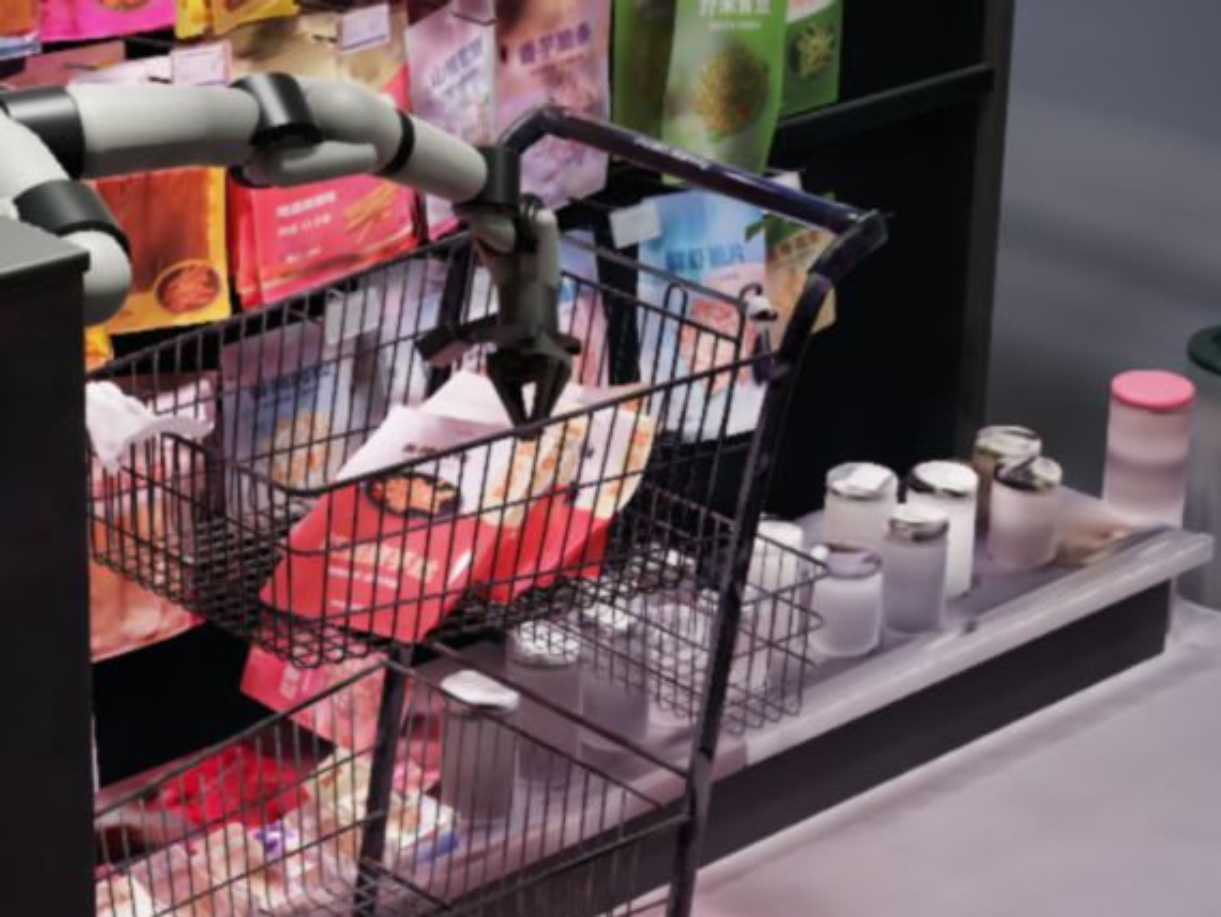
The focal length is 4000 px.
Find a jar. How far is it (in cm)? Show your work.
Pixel: (913, 579)
Opposite edges: (911, 633), (917, 503)
Size in the image = √((917 - 911)² + (633 - 503)²) = 130 px
Real size ≈ 16.2 cm
Distance from the camera = focal length · real size / size in the image = 4000 · 16.2 / 130 = 498.5 cm
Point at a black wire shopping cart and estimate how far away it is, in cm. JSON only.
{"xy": [857, 232], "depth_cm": 369.7}
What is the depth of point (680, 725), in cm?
469.6
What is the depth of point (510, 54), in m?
4.330
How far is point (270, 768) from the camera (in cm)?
443.2
